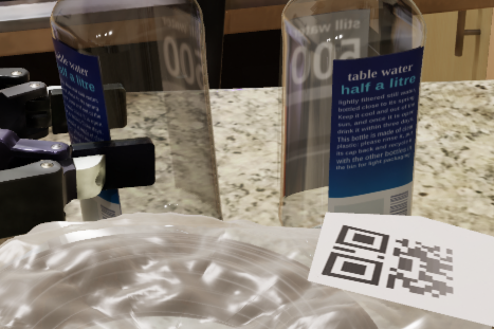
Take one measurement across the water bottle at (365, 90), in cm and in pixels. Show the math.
Real size ≈ 7.2 cm
Endpoints: (278, 87), (420, 93)
Size in pixels = √((420 − 278)² + (93 − 87)²) = 142 px
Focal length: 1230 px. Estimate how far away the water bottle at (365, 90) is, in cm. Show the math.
Depth = focal length × real size / size in pixels = 1230 × 7.2 / 142 = 62.4 cm
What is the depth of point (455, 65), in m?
1.998
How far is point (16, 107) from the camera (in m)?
0.596
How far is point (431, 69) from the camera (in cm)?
216.6
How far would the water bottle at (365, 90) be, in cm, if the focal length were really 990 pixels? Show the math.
Depth = focal length × real size / size in pixels = 990 × 7.2 / 142 = 50.2 cm
